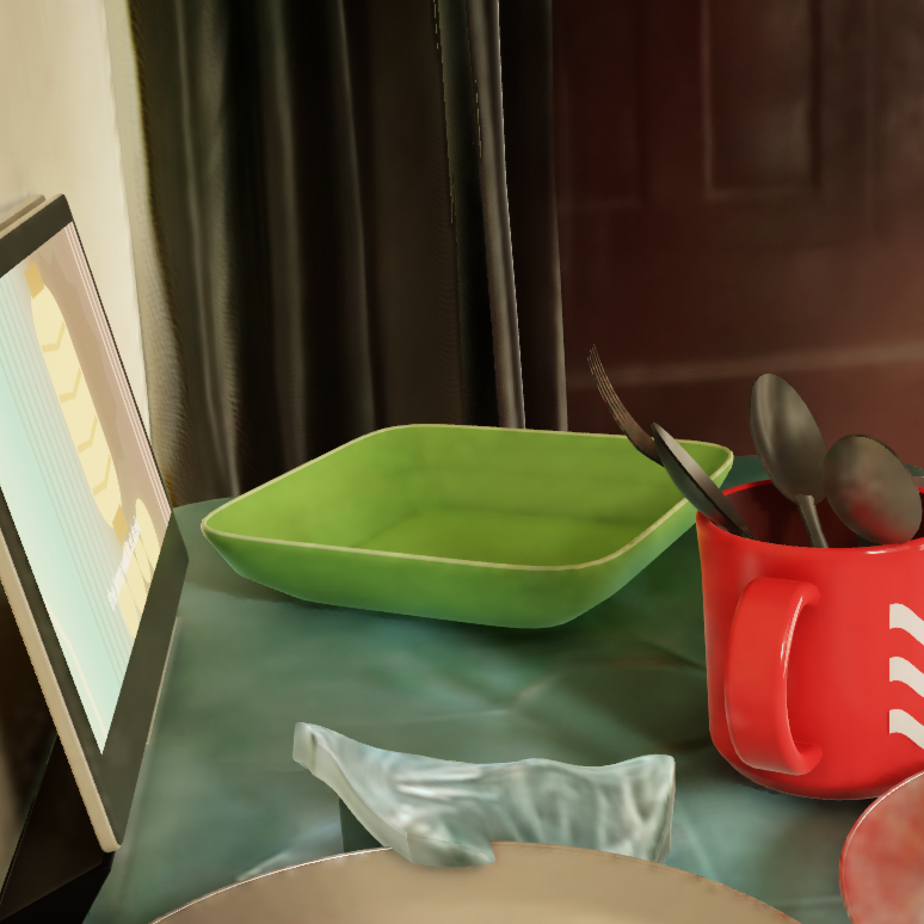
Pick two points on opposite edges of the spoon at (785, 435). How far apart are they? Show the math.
Real size ≈ 5.7 cm
Edges: (761, 376), (820, 521)
Apparent size = √((820 − 761)² + (521 − 376)²) = 157 px
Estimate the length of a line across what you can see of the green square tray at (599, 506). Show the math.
Real size ≈ 21.9 cm
Edges: (216, 509), (676, 538)
Apparent size = √((676 − 216)² + (538 − 509)²) = 461 px
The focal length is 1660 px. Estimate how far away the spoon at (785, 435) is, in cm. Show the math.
Depth = focal length × real size ÷ apparent size = 1660 × 5.7 ÷ 157 = 60.3 cm
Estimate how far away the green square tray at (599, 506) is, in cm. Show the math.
Depth = focal length × real size ÷ apparent size = 1660 × 21.9 ÷ 461 = 78.9 cm
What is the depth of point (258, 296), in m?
1.128
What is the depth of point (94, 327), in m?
0.692
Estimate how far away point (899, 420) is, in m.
1.326
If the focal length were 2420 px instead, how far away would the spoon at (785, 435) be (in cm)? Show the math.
Depth = focal length × real size ÷ apparent size = 2420 × 5.7 ÷ 157 = 87.9 cm
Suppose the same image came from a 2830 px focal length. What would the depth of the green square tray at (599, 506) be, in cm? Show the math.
Depth = focal length × real size ÷ apparent size = 2830 × 21.9 ÷ 461 = 134.4 cm
